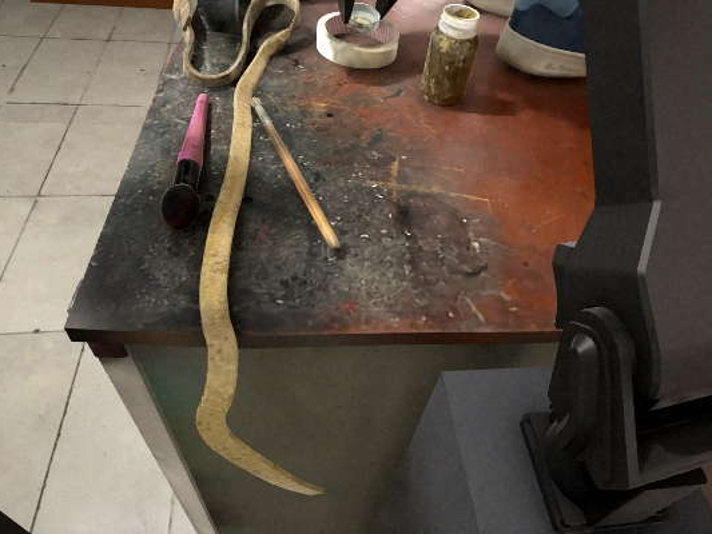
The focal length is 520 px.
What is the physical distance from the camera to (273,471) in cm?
37.8

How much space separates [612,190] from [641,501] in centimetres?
14.3

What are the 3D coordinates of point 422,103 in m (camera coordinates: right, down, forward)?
(0.070, -0.171, 0.536)

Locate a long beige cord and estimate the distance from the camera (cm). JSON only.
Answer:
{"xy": [210, 427], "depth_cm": 32.3}

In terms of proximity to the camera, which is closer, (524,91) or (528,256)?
(528,256)

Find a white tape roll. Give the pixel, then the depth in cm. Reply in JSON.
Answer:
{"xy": [345, 52], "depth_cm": 55.9}

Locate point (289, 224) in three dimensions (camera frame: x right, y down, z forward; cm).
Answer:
(-5.1, -3.2, 39.9)

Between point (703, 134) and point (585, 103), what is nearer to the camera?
point (703, 134)

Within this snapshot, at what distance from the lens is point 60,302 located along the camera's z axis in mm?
1644

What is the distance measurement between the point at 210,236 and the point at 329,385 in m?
0.187

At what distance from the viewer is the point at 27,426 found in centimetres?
138.1

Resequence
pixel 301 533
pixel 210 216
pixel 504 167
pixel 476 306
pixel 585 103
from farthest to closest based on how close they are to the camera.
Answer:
pixel 301 533
pixel 585 103
pixel 504 167
pixel 210 216
pixel 476 306

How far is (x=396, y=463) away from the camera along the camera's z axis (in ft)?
2.070

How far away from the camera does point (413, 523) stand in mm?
403

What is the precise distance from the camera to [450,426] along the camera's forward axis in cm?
31.0

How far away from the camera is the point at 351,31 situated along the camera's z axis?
0.624 m

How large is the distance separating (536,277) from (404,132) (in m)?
0.197

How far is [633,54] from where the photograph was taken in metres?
0.195

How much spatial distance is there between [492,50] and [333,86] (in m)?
0.239
